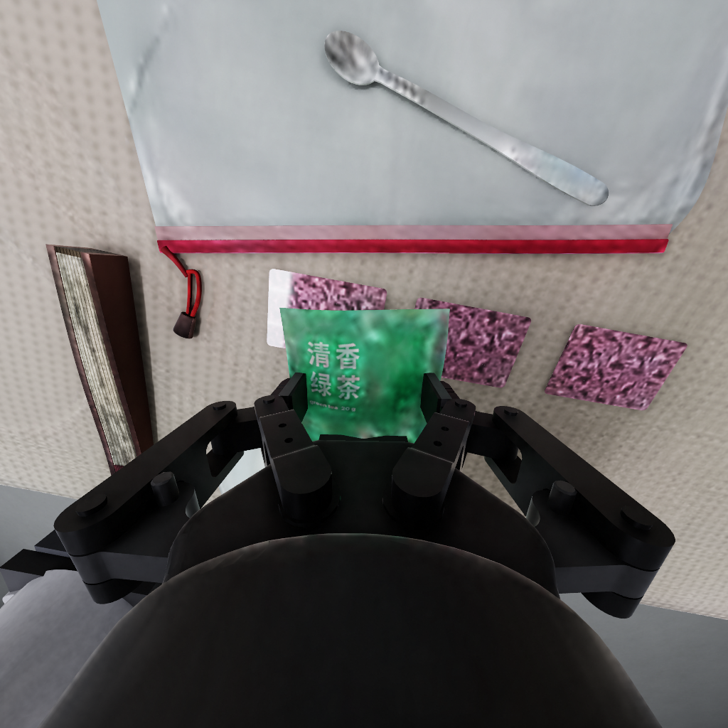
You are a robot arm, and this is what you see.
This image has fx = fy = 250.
> Please tell me the depth of the spoon at 352,67 as seen from the camera. In millimeters, please. Number only.
139
> How far is the pink paper square at 579,375 from where the picture was taken in millimeters? Number only.
197
> If you measured straight from the spoon at 352,67 to the pink paper square at 579,375 with a ruler, what would you get in millimeters? Number only.
254
> Which is closer to the camera if you compare the folding fan at 101,324 and the spot at 427,552?
spot at 427,552
> The spot at 709,11 is how far from the camera in millimeters? Number only.
127
> Farther one, the spot at 11,310 or the spot at 174,42?
spot at 11,310
